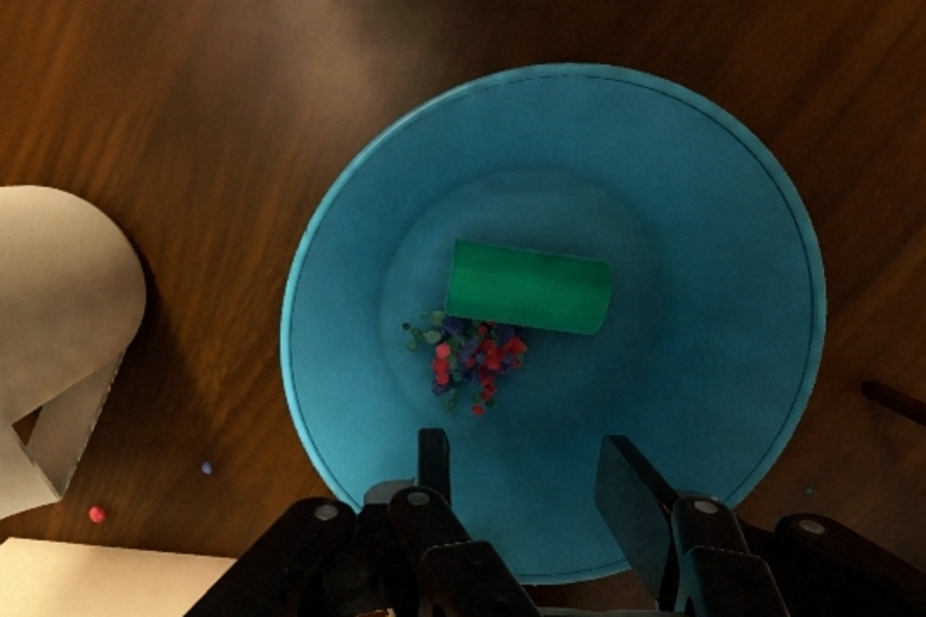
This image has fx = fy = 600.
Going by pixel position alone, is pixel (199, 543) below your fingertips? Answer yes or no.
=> Yes
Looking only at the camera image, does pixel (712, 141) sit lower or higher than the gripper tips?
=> Higher
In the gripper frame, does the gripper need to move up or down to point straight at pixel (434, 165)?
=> Up
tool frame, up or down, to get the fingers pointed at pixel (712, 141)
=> Up
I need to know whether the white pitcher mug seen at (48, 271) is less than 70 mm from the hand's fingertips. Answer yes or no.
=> No
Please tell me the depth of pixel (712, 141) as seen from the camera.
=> 181 mm
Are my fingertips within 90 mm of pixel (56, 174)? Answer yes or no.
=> No
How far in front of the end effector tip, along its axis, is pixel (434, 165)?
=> 64 mm
